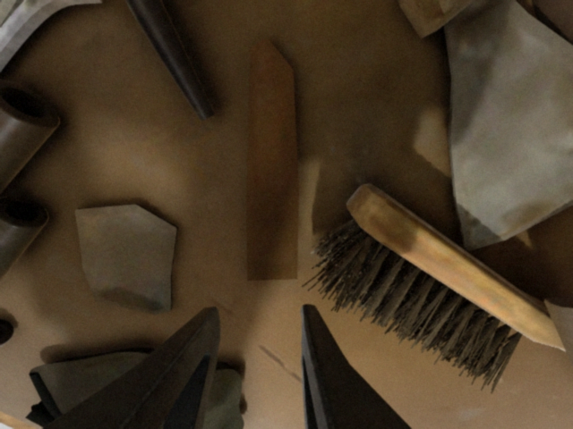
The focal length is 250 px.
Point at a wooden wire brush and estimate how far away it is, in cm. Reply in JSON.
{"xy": [439, 313], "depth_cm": 10.6}
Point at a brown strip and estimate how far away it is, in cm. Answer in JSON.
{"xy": [277, 256], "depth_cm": 11.9}
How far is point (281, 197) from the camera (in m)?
0.107
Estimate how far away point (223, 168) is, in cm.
10.5
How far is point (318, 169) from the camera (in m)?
0.105
